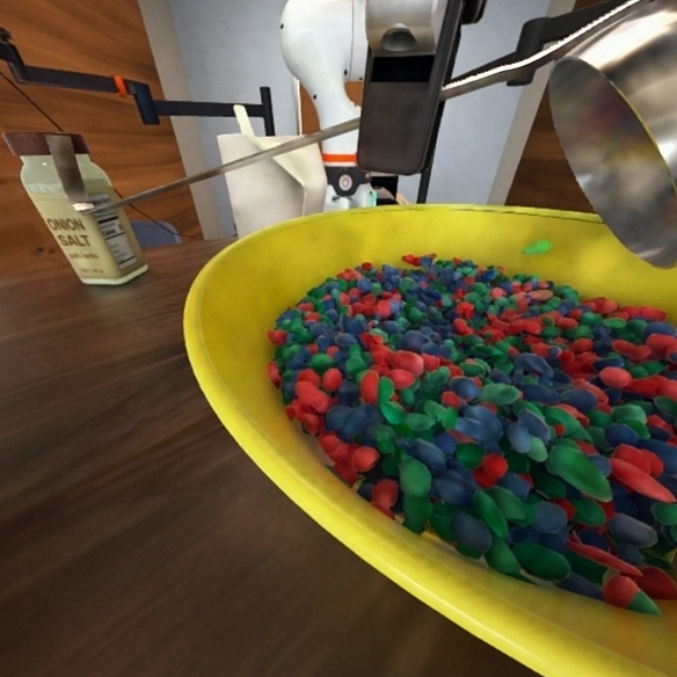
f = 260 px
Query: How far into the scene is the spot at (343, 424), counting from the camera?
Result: Looks like 0.06 meters.
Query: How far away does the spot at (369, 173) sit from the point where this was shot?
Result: The camera is 0.62 meters from the spot at (369, 173).
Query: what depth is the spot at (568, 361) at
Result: It's 0.10 meters away.
